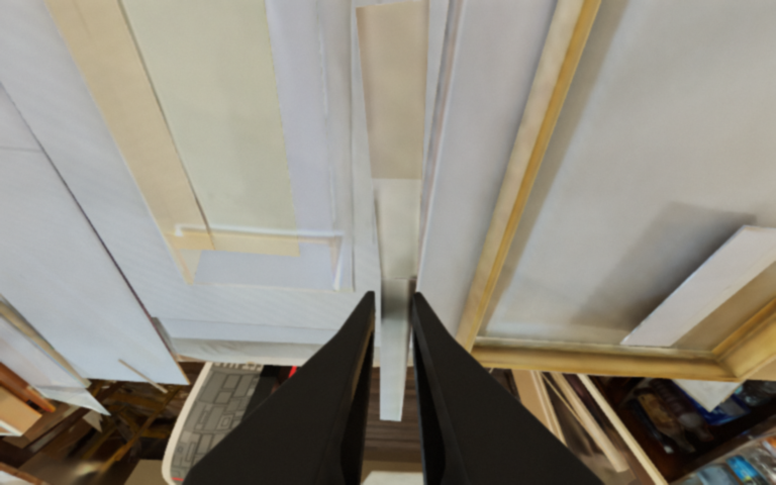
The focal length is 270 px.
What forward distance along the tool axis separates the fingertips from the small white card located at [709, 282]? 0.04 m
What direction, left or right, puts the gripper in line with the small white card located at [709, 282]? Right
